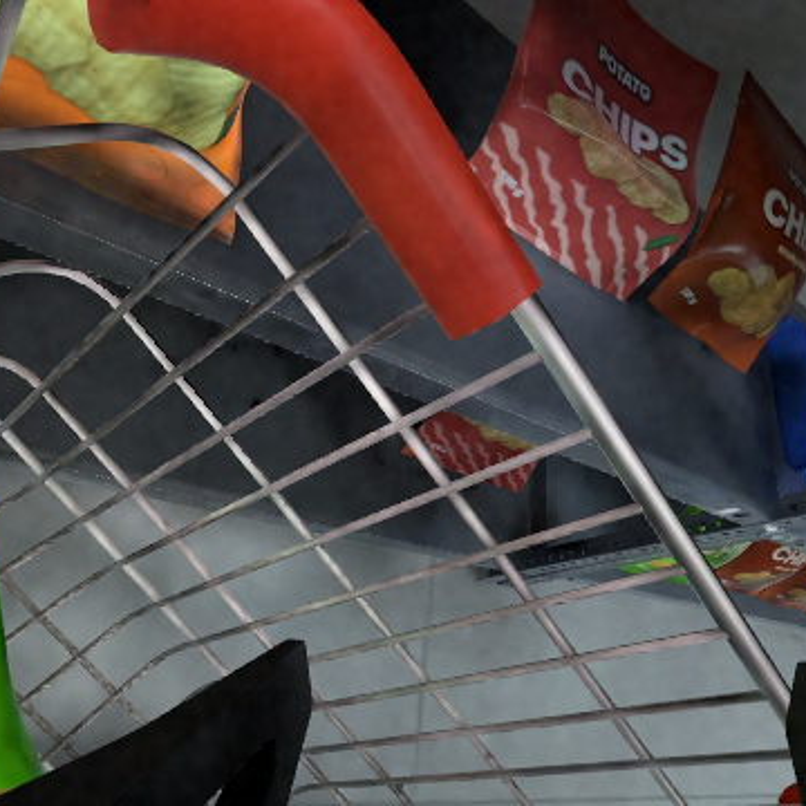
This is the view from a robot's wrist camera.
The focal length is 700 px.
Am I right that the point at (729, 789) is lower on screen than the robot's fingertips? Yes.
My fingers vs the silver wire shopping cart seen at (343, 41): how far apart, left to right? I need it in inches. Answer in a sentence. The arm's lateral step to align the jaws with the silver wire shopping cart seen at (343, 41) is 1.6 inches left.
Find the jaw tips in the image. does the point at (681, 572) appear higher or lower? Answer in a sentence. The point at (681, 572) is higher in the image.
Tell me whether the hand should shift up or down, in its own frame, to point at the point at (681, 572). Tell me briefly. Move down.
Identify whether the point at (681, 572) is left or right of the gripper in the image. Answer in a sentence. In the photo, the point at (681, 572) is found to the right of the gripper.
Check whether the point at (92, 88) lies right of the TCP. no
